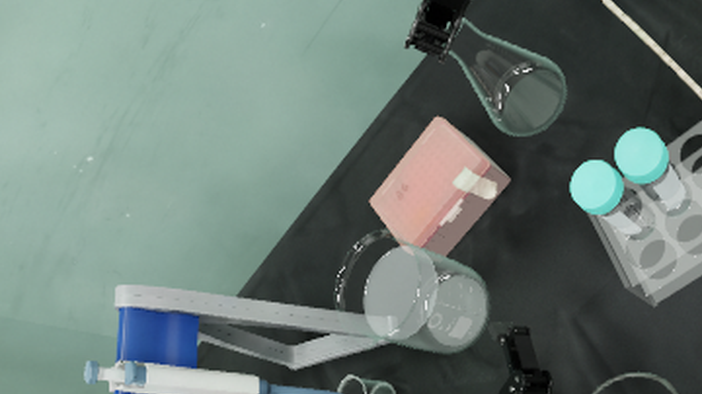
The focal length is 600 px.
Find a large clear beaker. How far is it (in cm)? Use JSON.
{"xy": [443, 311], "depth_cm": 47.6}
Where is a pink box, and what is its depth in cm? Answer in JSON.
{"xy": [451, 170], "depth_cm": 52.8}
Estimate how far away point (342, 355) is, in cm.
64.9
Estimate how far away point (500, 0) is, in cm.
59.1
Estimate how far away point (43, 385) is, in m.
1.211
